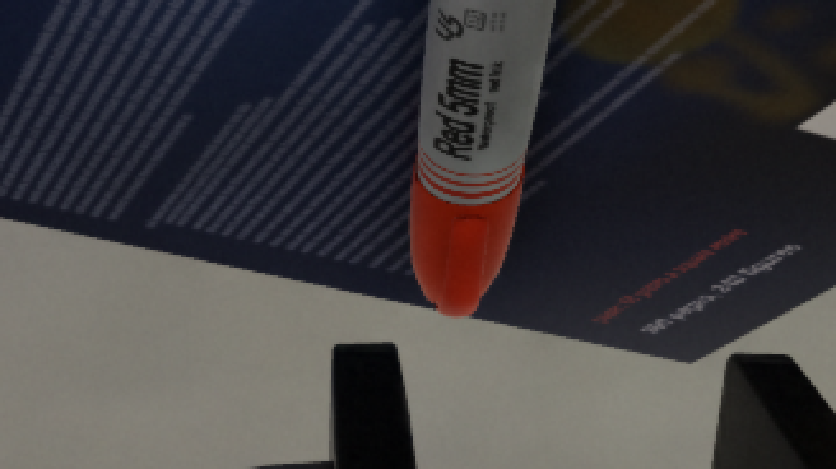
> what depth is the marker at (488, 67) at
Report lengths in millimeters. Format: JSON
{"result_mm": 247}
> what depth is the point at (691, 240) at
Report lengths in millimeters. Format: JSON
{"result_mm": 338}
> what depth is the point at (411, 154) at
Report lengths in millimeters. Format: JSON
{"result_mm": 305}
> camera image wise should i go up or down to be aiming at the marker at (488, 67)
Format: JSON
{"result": "up"}
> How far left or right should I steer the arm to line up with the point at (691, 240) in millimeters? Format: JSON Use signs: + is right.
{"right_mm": 60}
